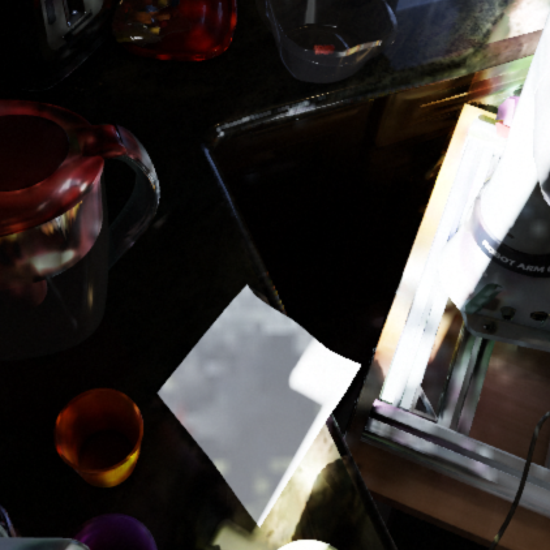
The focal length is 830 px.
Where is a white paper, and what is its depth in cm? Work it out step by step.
Position in the image: (243, 389)
Edge pixels: (210, 458), (301, 327)
Size in the image = sqrt((301 - 210)^2 + (458 - 327)^2) = 160 px
Actual size: about 17.0 cm
Distance = focal length * actual size / size in the image = 830 * 17.0 / 160 = 88.2 cm
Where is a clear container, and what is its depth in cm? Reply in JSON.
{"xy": [318, 8], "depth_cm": 114.0}
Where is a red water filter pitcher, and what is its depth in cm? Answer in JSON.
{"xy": [44, 262], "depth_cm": 69.5}
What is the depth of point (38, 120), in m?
0.694
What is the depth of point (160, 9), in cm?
111.3
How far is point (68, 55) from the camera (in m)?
1.027
